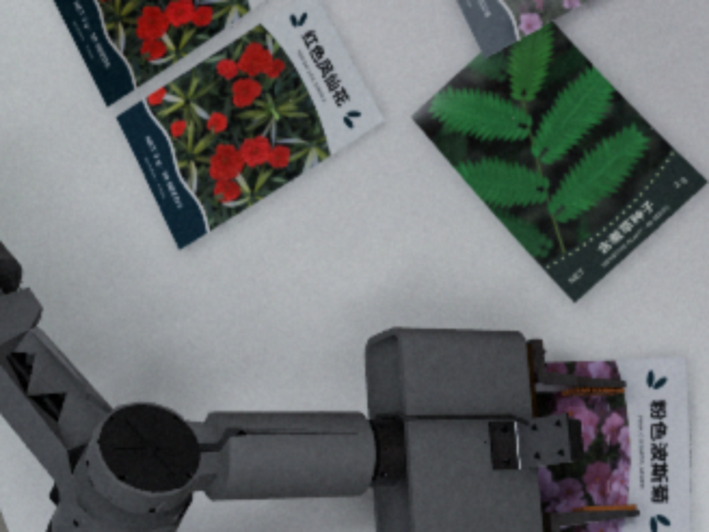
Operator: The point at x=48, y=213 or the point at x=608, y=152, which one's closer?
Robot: the point at x=608, y=152
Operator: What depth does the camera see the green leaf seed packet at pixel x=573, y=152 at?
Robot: 100.2 centimetres
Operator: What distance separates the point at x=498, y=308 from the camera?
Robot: 100.5 centimetres
